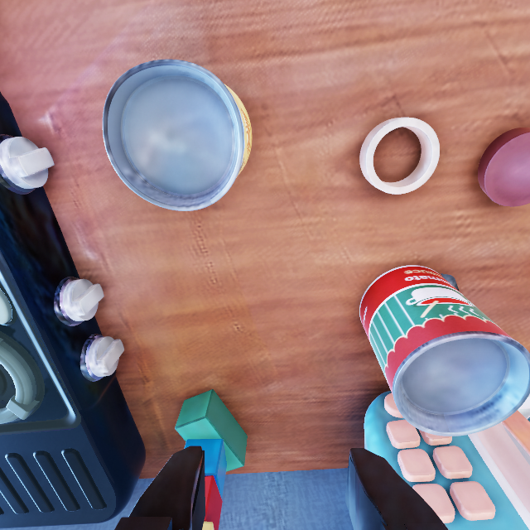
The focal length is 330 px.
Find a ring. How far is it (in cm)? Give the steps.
Location: (430, 164)
Edges: (359, 156), (439, 156)
Apparent size = 439 - 359 = 80 px
Physical size ≈ 4.3 cm
Distance = focal length × physical size / apparent size = 330 × 4.3 / 80 = 17.7 cm
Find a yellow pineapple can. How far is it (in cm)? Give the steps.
Location: (173, 139)
Edges: (131, 189), (216, 76)
Apparent size = √((216 - 131)² + (189 - 76)²) = 141 px
Physical size ≈ 6.6 cm
Distance = focal length × physical size / apparent size = 330 × 6.6 / 141 = 15.4 cm
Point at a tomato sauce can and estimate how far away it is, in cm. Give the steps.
Location: (405, 331)
Edges: (393, 398), (480, 310)
Apparent size = √((480 - 393)² + (398 - 310)²) = 124 px
Physical size ≈ 6.6 cm
Distance = focal length × physical size / apparent size = 330 × 6.6 / 124 = 17.6 cm
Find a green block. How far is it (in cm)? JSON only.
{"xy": [204, 410], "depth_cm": 25.9}
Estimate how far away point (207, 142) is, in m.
0.158
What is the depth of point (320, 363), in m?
0.264
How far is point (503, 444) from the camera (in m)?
0.212
